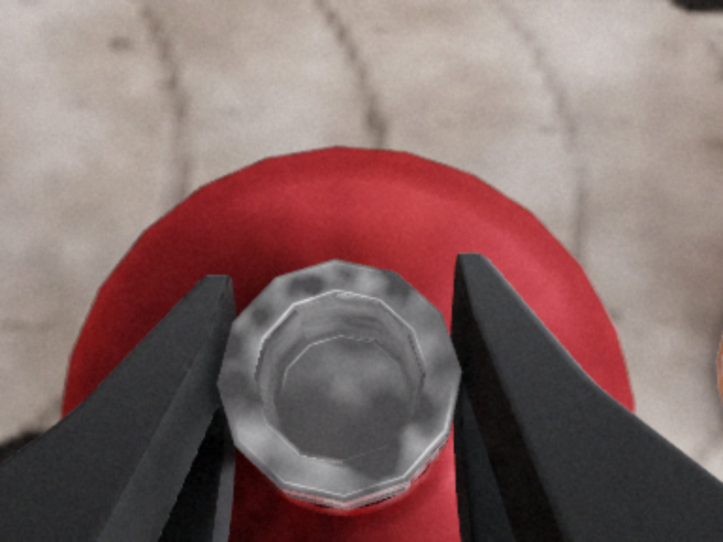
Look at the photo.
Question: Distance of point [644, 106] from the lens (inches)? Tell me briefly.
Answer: The camera is separated from point [644, 106] by 15.3 inches.

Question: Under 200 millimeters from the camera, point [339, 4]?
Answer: No

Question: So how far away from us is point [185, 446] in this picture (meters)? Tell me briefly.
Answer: Point [185, 446] is at a depth of 0.087 meters.

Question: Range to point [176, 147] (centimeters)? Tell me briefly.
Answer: Looking through the camera, point [176, 147] is about 38.6 centimeters away.

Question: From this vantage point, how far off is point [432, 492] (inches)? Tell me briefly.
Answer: Point [432, 492] has a depth from the camera of 4.8 inches.

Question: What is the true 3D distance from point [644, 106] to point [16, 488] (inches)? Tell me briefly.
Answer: Point [644, 106] and point [16, 488] sit about 14.0 inches from each other.

